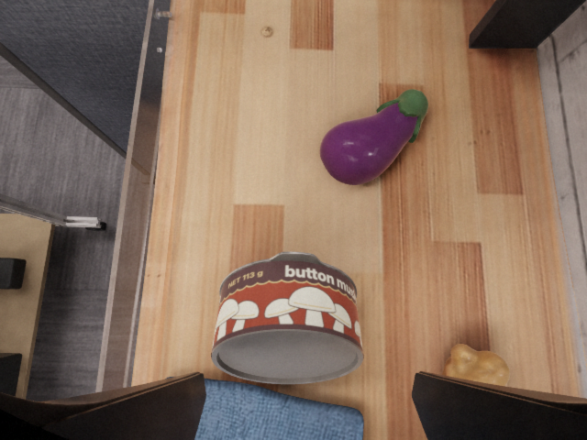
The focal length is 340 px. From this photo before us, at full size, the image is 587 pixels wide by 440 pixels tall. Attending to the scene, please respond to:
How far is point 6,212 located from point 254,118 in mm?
876

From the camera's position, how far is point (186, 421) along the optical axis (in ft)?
0.33

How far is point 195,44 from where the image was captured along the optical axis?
22.8 cm

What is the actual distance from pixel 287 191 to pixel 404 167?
0.07 metres

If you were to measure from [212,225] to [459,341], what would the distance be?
158 millimetres

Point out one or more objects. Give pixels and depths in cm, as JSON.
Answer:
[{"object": "purple eggplant", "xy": [347, 150], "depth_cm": 19.5}]

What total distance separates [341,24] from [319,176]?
0.11m

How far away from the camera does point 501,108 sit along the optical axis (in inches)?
8.85

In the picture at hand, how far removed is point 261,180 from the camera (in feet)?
0.69

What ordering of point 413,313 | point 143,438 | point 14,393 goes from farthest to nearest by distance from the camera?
point 14,393 → point 413,313 → point 143,438

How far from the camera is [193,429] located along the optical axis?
0.11 meters

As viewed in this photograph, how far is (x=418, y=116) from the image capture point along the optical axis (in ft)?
0.69

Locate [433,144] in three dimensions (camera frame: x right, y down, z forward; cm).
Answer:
(9.0, -4.9, 21.8)

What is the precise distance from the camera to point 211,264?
0.20m

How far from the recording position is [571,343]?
7.69 inches

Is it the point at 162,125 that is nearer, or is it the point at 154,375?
the point at 154,375

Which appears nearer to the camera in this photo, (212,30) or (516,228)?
(516,228)

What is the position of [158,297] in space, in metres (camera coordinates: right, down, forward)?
(-0.077, 0.044, 0.194)
